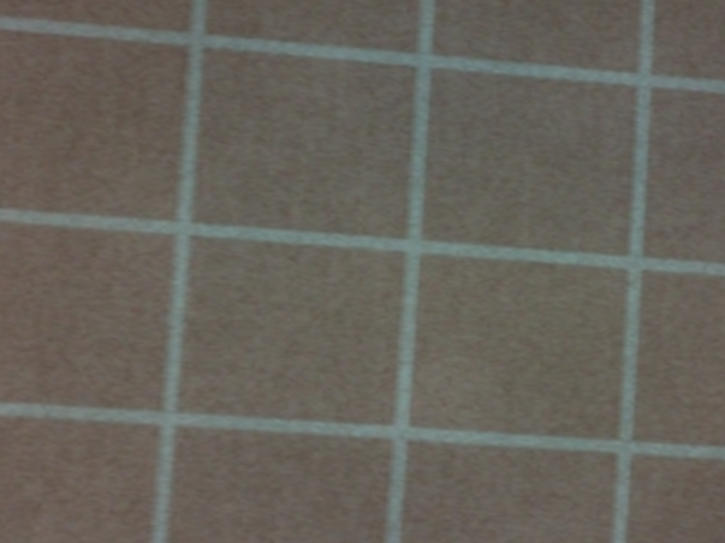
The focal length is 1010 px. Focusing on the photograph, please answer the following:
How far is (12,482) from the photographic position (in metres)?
0.203

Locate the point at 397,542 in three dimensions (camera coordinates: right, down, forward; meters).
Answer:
(0.007, 0.055, 0.205)

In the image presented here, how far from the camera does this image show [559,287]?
20.9 cm

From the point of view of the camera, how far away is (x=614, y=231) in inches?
8.28

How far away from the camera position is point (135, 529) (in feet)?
0.667

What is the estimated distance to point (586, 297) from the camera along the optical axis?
0.687 feet

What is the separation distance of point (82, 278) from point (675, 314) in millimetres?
122

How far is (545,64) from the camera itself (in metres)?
0.212

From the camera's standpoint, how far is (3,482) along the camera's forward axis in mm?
203

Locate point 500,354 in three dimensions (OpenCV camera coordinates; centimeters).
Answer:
(2.9, 1.7, 20.8)

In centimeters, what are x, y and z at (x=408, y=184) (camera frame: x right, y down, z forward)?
(1.0, -1.8, 20.9)

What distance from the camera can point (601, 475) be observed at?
0.681 feet

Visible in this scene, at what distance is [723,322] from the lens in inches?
8.27

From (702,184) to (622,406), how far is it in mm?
50

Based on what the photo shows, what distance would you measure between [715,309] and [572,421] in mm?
39

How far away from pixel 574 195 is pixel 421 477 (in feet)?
0.219

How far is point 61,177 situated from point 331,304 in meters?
0.060
